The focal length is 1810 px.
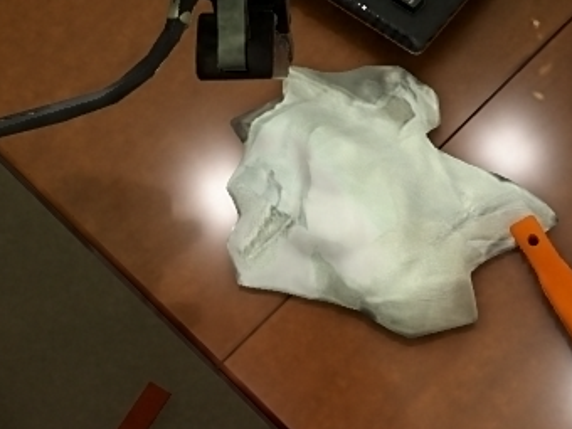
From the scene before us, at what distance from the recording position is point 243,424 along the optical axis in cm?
163.9

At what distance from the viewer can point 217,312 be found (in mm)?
857

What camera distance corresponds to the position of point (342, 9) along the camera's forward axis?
898mm

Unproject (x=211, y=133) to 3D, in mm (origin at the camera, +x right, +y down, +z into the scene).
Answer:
(-37, -40, 894)

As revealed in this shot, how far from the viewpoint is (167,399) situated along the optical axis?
5.408 feet

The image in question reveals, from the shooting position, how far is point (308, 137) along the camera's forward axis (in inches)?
34.73

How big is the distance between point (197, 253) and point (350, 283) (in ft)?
0.250

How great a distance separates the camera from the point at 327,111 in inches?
35.07

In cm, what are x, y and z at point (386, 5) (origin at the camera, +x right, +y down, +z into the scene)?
(4.9, -10.2, 89.0)

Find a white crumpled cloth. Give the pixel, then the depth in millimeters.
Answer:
[345, 207], 866 millimeters

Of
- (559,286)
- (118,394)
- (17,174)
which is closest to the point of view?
(559,286)

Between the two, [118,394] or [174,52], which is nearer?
[174,52]

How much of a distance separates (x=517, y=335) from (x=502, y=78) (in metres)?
0.135

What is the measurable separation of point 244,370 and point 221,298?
0.125ft

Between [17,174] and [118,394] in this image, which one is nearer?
[17,174]

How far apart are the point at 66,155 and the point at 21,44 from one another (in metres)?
0.068

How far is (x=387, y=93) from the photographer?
89.3 cm

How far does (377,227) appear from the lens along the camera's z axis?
861 mm
